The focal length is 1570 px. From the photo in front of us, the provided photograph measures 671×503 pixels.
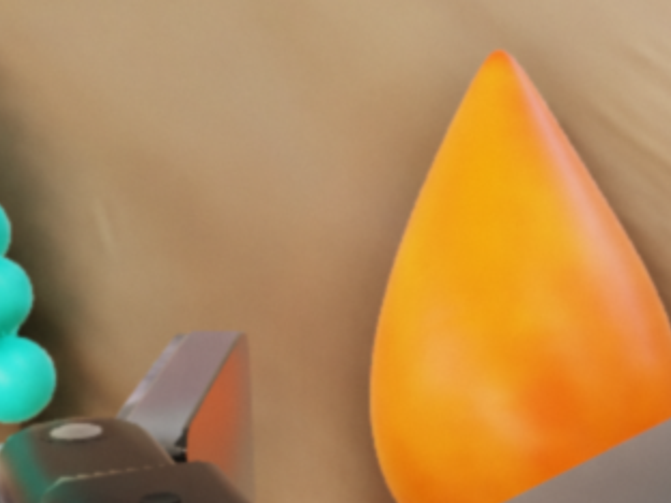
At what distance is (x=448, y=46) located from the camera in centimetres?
24.2

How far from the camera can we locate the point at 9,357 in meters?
0.204

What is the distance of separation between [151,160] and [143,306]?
0.024 meters

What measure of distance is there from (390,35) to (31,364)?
78mm

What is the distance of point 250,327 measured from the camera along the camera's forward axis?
0.719ft

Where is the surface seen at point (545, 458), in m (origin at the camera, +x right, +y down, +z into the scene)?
(0.024, 0.024, 0.180)

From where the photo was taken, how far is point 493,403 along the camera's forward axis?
0.182m

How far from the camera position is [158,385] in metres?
0.144

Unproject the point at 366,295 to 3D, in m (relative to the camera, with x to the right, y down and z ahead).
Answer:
(0.004, 0.006, 0.221)

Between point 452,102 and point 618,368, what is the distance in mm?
65

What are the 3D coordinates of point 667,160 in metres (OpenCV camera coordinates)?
(0.049, -0.013, 0.229)

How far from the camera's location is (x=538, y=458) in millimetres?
180

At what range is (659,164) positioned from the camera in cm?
22.9

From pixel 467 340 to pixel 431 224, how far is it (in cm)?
2.2

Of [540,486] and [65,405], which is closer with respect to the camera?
[540,486]

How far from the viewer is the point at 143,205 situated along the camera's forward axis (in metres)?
0.230

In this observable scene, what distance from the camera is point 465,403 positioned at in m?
0.184

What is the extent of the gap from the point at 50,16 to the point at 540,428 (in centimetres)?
11.2
